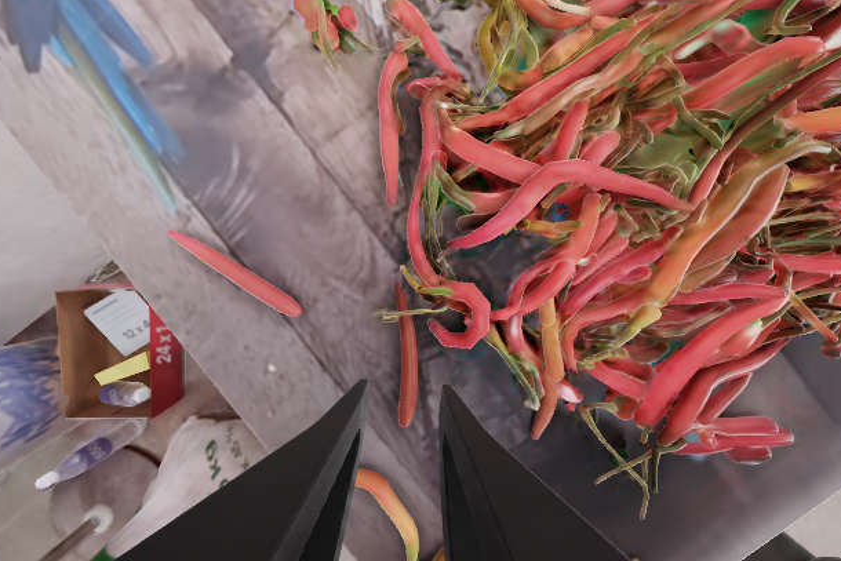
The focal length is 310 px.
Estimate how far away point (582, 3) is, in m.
0.136
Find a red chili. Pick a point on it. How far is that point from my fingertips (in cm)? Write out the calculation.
Where the fingertips would meet: at (404, 398), depth ≈ 10.9 cm
Red chili: at (407, 341), depth ≈ 14.4 cm
Ahead = object depth − fingertip depth = 14.4 − 10.9 = 3.5 cm
Right of the fingertips ≈ -0.1 cm
Down from the fingertips ≈ -0.9 cm
Straight-line distance = √(ahead² + right² + down²) = √(3.5² + (-0.1)² + (-0.9)²) = 3.6 cm
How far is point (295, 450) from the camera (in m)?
0.061
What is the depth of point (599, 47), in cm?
12.0
